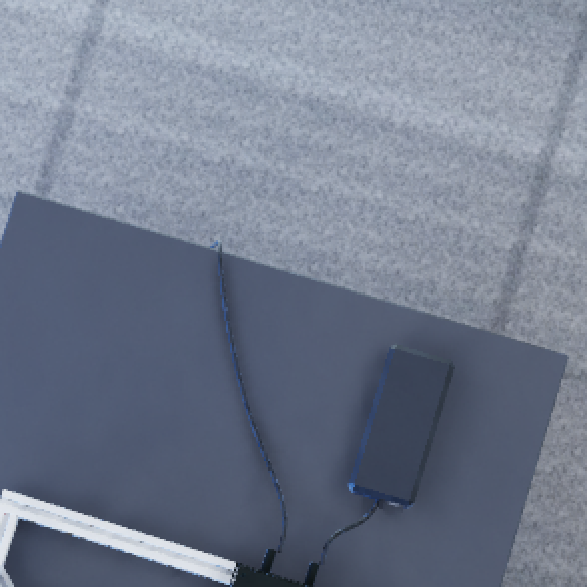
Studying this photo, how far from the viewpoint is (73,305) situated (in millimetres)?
4511

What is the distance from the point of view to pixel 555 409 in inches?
203.07

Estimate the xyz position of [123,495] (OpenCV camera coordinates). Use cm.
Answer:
(-15.5, 18.5, 448.8)

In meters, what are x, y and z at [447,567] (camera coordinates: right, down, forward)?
(0.141, 0.250, 4.483)

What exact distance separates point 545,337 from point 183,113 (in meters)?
0.450

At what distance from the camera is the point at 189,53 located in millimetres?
5203

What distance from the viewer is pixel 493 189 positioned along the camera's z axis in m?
5.188

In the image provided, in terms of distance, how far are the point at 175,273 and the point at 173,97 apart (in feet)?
2.317

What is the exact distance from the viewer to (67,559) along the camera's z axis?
4479mm

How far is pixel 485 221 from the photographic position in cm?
518.4

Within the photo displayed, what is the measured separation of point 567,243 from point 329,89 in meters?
0.300

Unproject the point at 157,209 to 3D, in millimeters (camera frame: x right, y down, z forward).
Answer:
(-144, -89, 5180)

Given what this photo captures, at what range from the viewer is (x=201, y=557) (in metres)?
4.459

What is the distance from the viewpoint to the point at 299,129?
5.194 metres

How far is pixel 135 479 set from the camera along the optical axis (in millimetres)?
4490

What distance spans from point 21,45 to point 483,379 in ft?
2.959

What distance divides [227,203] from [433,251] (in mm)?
223

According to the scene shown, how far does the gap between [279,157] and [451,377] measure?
73.5 cm
